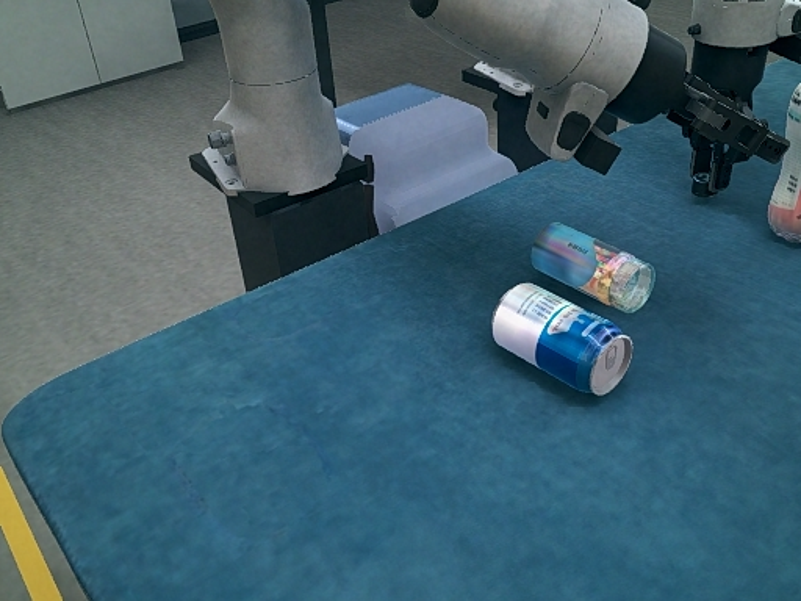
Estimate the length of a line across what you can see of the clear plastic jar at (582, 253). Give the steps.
True size: about 5.3 cm
Endpoints: (567, 284), (591, 236)
Size in the image = sqrt((591 - 567)^2 + (284 - 236)^2) = 54 px
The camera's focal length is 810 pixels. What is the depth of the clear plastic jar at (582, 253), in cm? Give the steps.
Distance = focal length * true size / size in the image = 810 * 5.3 / 54 = 79.5 cm
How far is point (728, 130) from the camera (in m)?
0.630
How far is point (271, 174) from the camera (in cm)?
102.7
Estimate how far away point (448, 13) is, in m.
0.577
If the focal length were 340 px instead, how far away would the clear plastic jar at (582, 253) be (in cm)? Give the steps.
Distance = focal length * true size / size in the image = 340 * 5.3 / 54 = 33.4 cm
